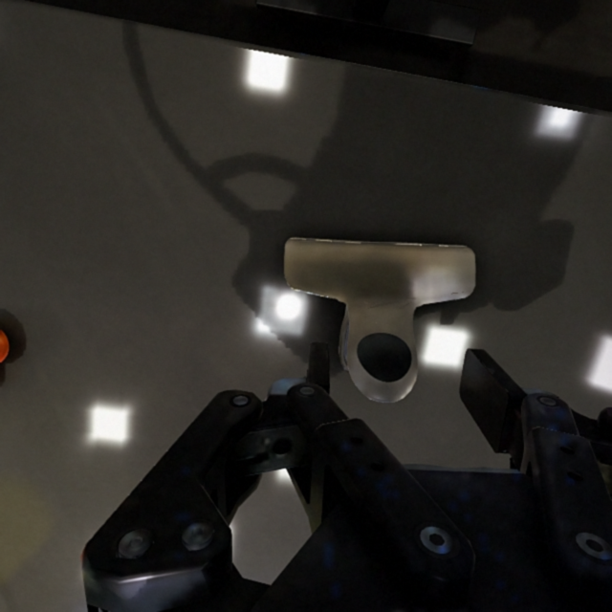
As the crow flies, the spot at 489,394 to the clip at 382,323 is 2 in.
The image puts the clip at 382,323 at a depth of 7 in.
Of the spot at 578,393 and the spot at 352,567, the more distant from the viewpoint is the spot at 578,393.
